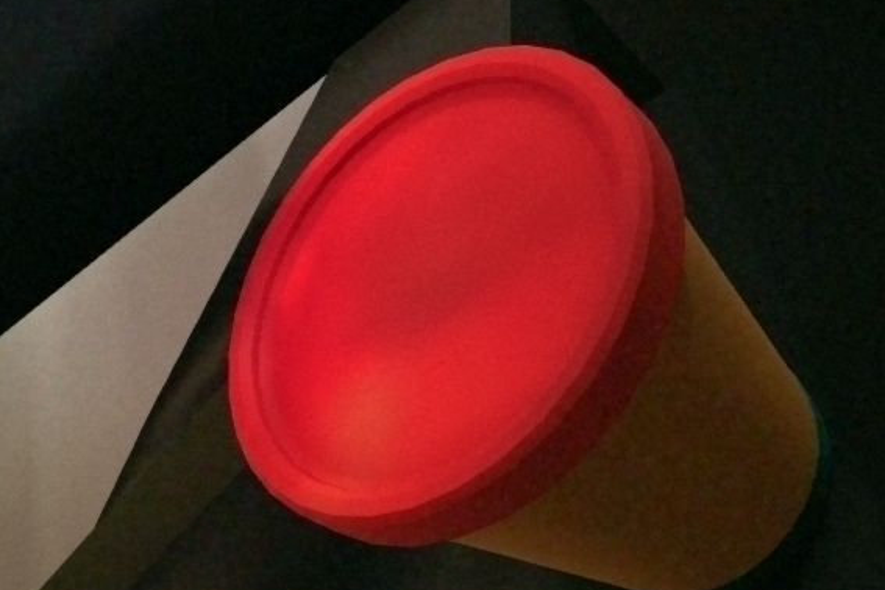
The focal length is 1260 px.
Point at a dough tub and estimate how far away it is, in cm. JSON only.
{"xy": [553, 272], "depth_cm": 13.9}
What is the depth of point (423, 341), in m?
0.149
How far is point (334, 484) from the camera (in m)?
0.149
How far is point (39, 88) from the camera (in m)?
0.384
